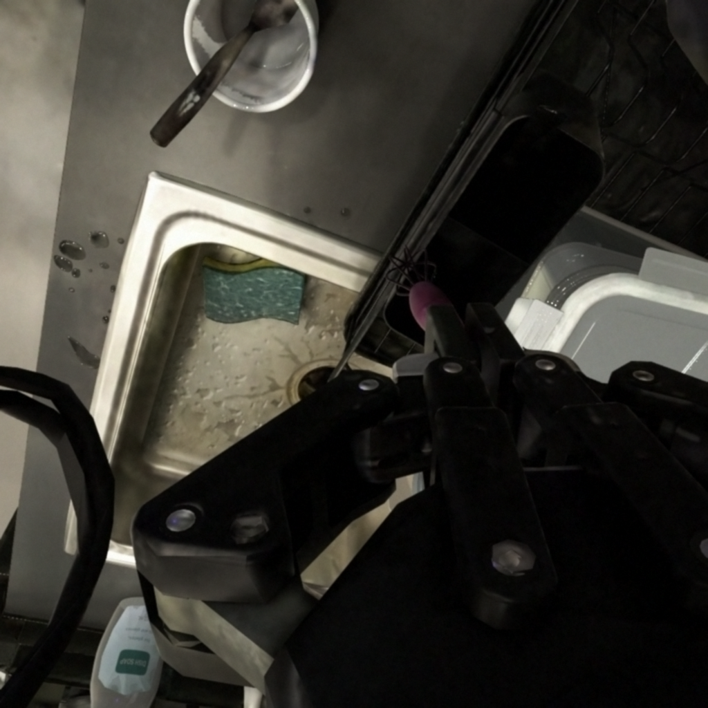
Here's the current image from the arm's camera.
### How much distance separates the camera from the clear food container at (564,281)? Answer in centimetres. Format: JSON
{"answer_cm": 33.0}

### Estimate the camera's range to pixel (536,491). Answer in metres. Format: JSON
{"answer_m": 0.092}

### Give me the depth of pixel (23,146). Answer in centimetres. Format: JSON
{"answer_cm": 129.8}

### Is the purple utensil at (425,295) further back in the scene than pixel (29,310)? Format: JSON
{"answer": false}

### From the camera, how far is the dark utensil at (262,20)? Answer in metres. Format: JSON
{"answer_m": 0.362}

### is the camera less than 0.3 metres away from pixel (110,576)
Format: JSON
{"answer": false}

